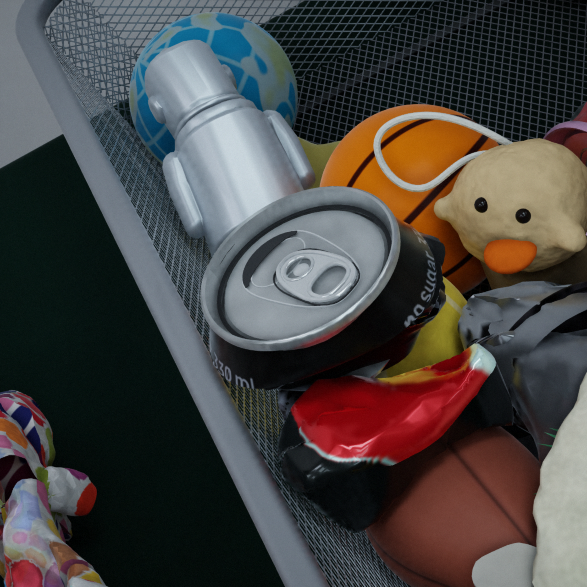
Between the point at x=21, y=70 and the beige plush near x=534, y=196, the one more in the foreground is the beige plush near x=534, y=196.
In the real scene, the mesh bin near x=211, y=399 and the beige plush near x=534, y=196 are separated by four inches, point to point.
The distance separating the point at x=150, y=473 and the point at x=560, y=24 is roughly nine inches.
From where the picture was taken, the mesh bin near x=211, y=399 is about nineteen inches away.
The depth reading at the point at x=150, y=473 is twenty-three inches.
